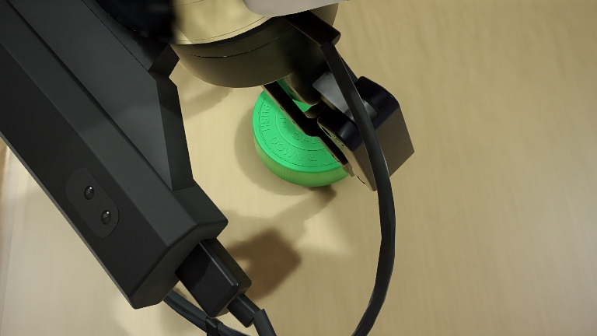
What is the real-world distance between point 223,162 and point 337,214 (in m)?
0.07

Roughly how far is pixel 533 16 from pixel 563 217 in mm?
140

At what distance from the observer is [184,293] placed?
1.212 feet

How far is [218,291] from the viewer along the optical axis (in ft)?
0.66

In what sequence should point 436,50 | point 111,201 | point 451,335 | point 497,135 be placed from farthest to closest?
point 436,50 → point 497,135 → point 451,335 → point 111,201

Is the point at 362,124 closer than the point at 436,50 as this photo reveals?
Yes

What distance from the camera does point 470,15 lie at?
1.464ft

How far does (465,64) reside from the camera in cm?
43.0

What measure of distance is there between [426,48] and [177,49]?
0.23 metres

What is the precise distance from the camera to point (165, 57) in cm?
21.6

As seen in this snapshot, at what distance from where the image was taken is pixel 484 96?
42.0 centimetres

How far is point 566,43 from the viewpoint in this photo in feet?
1.43

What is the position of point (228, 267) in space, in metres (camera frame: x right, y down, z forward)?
(-0.021, 0.029, 0.201)

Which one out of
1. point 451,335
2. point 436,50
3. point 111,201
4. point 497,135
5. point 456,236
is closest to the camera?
point 111,201

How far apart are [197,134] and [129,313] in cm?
11.2

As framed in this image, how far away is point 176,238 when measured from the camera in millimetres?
192

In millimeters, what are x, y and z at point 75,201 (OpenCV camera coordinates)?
(-67, 10, 206)

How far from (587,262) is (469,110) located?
110 mm

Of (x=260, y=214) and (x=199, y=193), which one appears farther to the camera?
(x=260, y=214)

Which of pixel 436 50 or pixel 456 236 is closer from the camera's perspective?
pixel 456 236

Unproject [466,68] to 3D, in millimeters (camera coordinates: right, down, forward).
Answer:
(105, -62, 429)

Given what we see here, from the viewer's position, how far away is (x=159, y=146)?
20.4cm

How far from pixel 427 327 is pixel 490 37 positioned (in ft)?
0.63
